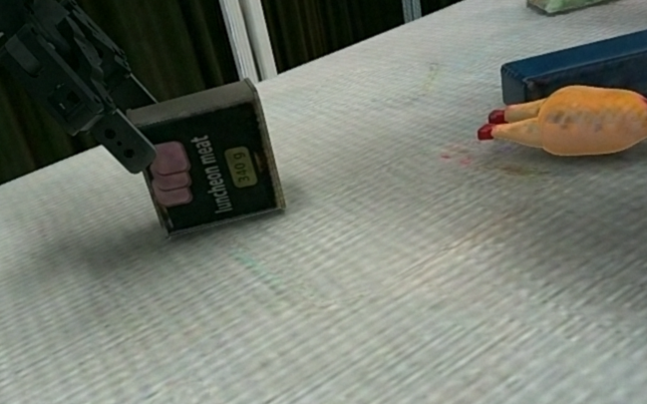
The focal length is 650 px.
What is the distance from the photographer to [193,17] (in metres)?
1.016

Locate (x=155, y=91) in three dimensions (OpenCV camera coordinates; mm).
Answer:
(-265, -173, 1012)

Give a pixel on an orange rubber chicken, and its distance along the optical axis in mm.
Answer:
(588, 129), 429 mm

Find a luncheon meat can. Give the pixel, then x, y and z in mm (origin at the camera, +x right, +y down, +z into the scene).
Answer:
[213, 169], at (-75, -22, 438)

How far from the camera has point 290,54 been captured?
3.818ft

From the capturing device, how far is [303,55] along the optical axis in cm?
119.4

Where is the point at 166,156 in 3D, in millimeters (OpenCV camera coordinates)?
(-105, -30, 428)

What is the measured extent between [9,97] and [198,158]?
594 millimetres

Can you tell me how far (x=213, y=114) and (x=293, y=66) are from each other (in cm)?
77.2

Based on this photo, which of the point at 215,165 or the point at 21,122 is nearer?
the point at 215,165

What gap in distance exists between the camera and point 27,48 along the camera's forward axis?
0.346 meters

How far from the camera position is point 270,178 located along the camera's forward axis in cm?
44.8

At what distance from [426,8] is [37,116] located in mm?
904

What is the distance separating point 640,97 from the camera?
17.06 inches

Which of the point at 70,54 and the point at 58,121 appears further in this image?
the point at 70,54

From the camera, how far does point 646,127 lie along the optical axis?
426mm

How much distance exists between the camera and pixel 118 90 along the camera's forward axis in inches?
18.54

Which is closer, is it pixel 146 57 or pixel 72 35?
pixel 72 35

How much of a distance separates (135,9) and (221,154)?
62.2 centimetres
